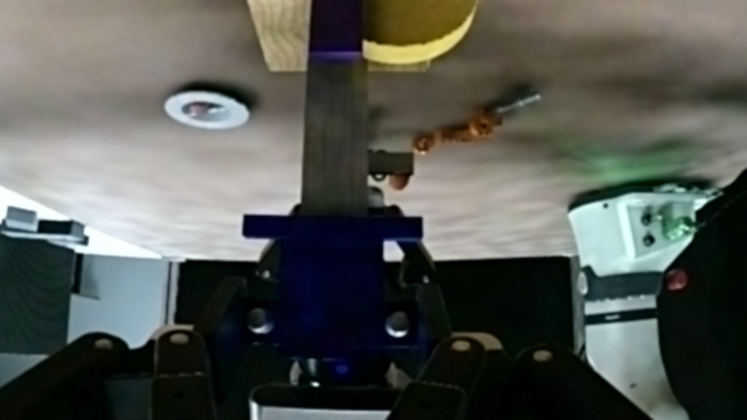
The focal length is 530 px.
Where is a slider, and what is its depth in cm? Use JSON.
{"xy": [337, 298], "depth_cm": 15.4}
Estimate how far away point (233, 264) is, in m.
1.427
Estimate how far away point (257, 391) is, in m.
0.327
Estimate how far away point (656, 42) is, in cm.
33.3
